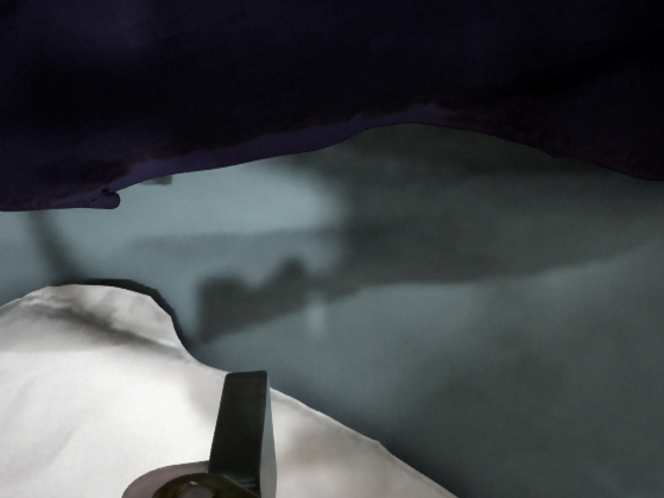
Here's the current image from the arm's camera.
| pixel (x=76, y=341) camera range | 10.2 inches |
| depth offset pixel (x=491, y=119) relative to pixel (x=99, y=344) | -1.5 inches |
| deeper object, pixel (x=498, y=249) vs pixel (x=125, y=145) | pixel (x=498, y=249) |
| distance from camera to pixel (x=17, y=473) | 9.9 inches |
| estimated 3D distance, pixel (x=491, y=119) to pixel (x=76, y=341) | 5.3 inches |
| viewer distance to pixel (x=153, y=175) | 8.4 inches |
